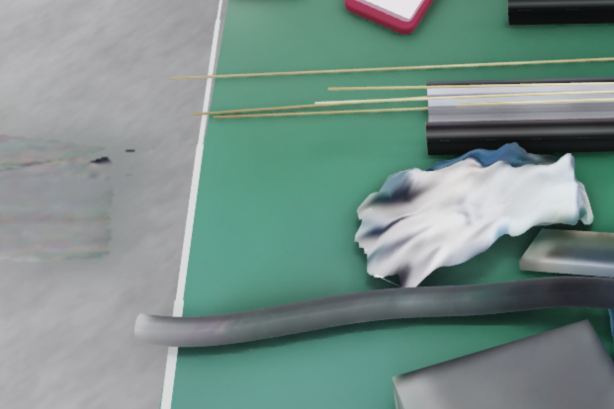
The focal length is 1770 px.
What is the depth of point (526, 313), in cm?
154.8
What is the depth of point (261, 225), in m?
1.65
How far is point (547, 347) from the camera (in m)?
1.46
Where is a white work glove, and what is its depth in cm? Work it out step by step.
Location: (420, 231)
Opposite edges: (362, 247), (581, 192)
Size in the image = √((581 − 362)² + (247 − 192)²) = 226 px
True size ≈ 20.1 cm
Distance = focal length × true size / size in the image = 1770 × 20.1 / 226 = 157.4 cm
